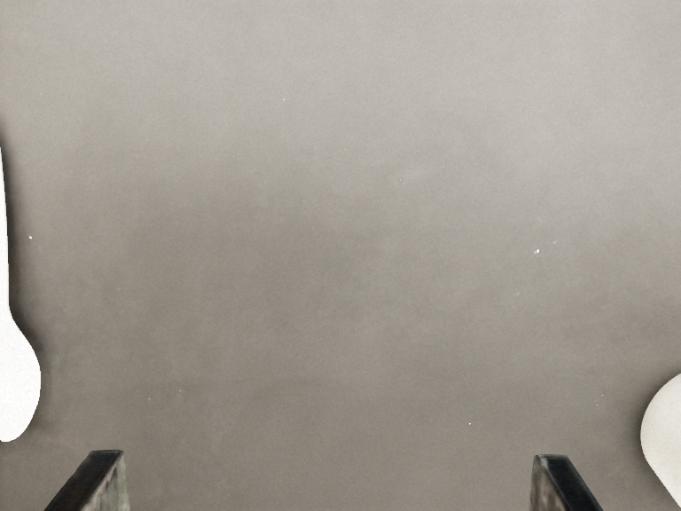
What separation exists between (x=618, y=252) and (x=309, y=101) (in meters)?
0.155

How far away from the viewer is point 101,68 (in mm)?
260

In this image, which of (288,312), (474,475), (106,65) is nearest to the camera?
(106,65)

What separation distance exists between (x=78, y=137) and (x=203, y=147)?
52mm

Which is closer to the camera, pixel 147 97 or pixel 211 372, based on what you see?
pixel 147 97

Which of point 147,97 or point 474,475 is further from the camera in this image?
point 474,475

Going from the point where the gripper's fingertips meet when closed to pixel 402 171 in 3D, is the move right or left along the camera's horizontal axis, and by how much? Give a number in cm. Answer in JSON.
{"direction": "right", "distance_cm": 3.0}

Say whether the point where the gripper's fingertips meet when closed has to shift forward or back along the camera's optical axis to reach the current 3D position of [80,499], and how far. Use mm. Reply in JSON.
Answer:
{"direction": "back", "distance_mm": 34}

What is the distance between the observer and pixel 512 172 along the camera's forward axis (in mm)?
277

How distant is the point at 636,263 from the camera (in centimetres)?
29.0

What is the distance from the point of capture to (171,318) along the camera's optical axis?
0.945 ft

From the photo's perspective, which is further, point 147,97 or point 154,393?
point 154,393

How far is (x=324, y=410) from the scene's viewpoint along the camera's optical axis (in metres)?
0.303

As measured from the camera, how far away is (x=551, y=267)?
0.289 meters

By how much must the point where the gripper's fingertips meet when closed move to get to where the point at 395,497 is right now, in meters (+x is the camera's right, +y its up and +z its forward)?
(0.031, -0.072, 0.167)

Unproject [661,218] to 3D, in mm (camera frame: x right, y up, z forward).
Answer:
(145, 17, 285)

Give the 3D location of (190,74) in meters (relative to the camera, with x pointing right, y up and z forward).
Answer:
(-0.062, 0.075, 0.262)

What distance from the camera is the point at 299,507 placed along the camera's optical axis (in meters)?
0.315

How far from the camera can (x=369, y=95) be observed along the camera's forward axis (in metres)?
0.267

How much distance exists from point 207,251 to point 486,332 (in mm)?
133

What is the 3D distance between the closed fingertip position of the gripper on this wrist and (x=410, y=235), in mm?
149

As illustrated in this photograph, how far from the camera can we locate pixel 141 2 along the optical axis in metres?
0.254

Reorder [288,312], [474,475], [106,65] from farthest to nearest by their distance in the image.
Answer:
[474,475] → [288,312] → [106,65]

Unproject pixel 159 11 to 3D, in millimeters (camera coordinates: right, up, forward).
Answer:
(-73, 98, 255)

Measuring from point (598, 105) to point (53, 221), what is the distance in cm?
24.0

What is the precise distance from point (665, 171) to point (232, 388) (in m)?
0.219

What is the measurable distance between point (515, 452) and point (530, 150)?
147 millimetres
